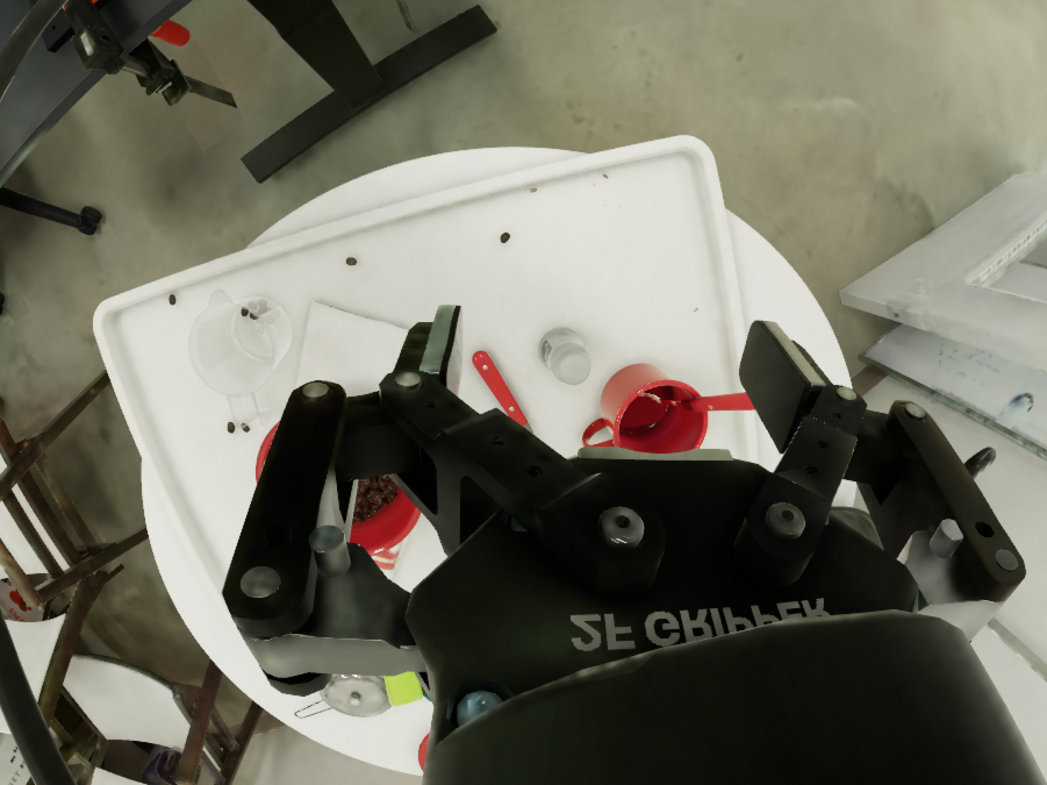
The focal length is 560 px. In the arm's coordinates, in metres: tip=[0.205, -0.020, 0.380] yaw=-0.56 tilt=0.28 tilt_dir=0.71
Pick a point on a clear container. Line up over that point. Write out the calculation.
Clear container: pixel (227, 362)
Where the gripper would land: (509, 245)
Gap right in the image ≈ -0.264 m
Gap up in the image ≈ -0.112 m
Image right, in the arm's axes = (cos(yaw), sin(yaw)) = (cos(-0.56), sin(-0.56)) = (0.847, -0.531)
Image up, in the arm's axes = (-sin(yaw), cos(yaw)) = (0.531, 0.847)
Move = gap right · image right + gap up · image up = -0.264 · (0.847, -0.531) + (-0.112) · (0.531, 0.847) = (-0.283, 0.045) m
New position = tip + move = (0.205, -0.020) + (-0.283, 0.045) = (-0.078, 0.025) m
Distance to move = √((-0.283)² + 0.045²) = 0.287 m
Lined up already (within 0.02 m)? 0.287 ≥ 0.02, so no
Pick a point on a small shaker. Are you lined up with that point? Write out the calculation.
Small shaker: pixel (557, 343)
Where the gripper would land: (509, 245)
Gap right in the image ≈ 0.045 m
Gap up in the image ≈ -0.083 m
Image right, in the arm's axes = (cos(yaw), sin(yaw)) = (cos(-0.56), sin(-0.56)) = (0.847, -0.531)
Image up, in the arm's axes = (-sin(yaw), cos(yaw)) = (0.531, 0.847)
Move = gap right · image right + gap up · image up = 0.045 · (0.847, -0.531) + (-0.083) · (0.531, 0.847) = (-0.006, -0.094) m
New position = tip + move = (0.205, -0.020) + (-0.006, -0.094) = (0.199, -0.114) m
Distance to move = √((-0.006)² + (-0.094)²) = 0.094 m
Lined up (within 0.02 m)? 0.094 ≥ 0.02, so no
